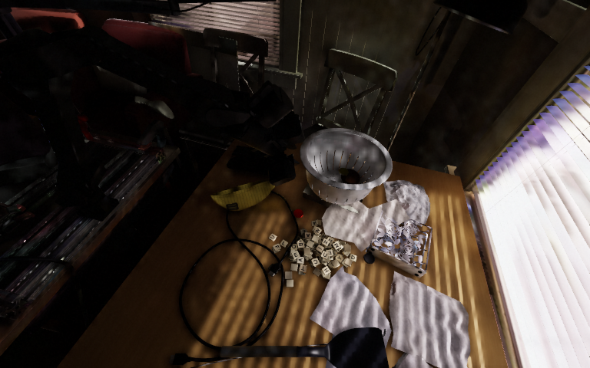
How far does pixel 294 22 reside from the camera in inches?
51.16

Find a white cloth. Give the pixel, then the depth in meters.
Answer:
[349, 307], 0.568 meters

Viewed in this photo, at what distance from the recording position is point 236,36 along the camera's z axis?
4.461 feet

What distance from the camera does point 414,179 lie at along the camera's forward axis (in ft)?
2.903

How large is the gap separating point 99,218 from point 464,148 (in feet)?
4.126

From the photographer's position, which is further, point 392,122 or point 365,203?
point 392,122

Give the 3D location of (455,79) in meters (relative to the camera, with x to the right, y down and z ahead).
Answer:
(0.832, -0.545, 1.214)

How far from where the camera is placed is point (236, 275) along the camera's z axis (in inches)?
23.87

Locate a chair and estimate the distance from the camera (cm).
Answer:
(259, 44), 133.4 cm

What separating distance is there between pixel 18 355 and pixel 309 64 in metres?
2.054

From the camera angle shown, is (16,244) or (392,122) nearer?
(16,244)

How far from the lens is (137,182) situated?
0.690m

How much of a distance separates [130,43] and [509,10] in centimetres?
188.3

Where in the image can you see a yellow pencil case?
(236,202)

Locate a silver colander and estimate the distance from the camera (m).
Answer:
[331,189], 0.638 m

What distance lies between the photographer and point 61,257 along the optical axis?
51.9 cm

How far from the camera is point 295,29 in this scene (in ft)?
4.341

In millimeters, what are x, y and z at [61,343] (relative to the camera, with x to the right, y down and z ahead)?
(-1080, 739, 1079)

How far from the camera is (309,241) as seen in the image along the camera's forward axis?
2.183 feet

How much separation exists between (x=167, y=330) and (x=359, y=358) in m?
0.421

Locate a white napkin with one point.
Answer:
(438, 333)

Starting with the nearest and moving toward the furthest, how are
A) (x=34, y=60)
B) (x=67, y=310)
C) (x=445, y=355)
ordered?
(x=34, y=60)
(x=445, y=355)
(x=67, y=310)
